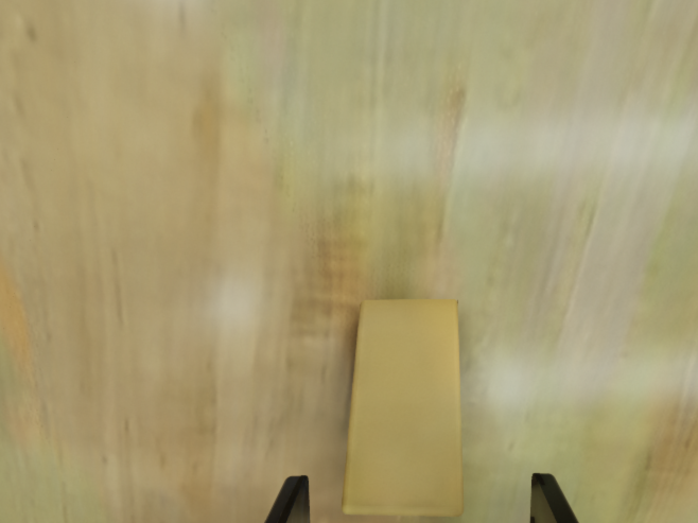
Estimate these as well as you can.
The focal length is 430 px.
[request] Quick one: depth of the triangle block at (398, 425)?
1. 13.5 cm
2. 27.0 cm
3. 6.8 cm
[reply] 1
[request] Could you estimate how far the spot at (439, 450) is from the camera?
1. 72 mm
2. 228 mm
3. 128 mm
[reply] 3
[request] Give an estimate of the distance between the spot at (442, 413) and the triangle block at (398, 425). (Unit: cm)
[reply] 1.5 cm.
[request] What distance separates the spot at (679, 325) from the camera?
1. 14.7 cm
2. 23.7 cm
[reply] 1
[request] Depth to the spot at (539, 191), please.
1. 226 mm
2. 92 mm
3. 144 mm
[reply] 3
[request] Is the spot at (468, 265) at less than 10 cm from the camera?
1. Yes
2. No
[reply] 2
